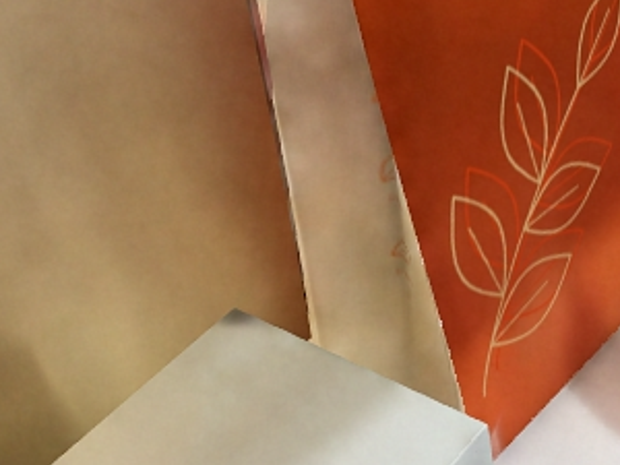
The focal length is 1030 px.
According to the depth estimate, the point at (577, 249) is 37.2 cm from the camera.
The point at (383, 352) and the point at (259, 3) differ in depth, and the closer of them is the point at (259, 3).
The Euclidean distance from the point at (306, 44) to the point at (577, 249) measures 13.0 cm.
